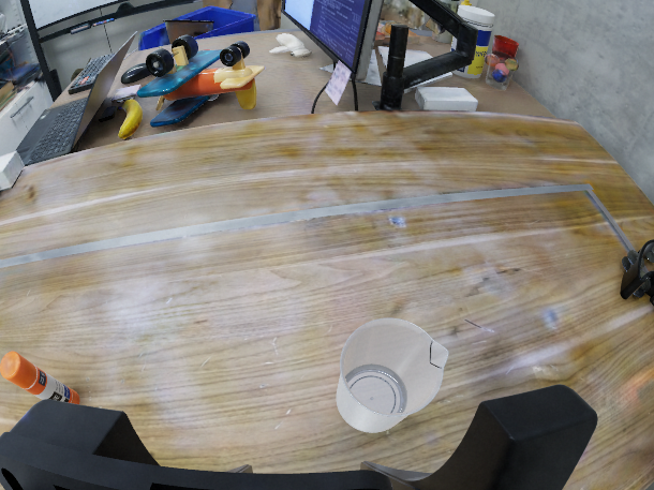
| the white power outlet box near <11, 162> depth estimate | 19.1 inches |
| the toy airplane near <177, 78> camera range | 24.9 inches |
| closer: the point at <47, 254> or the clear measuring cup near <377, 388> | the clear measuring cup near <377, 388> |
| the black laptop near <53, 125> z distance from camera | 26.5 inches |
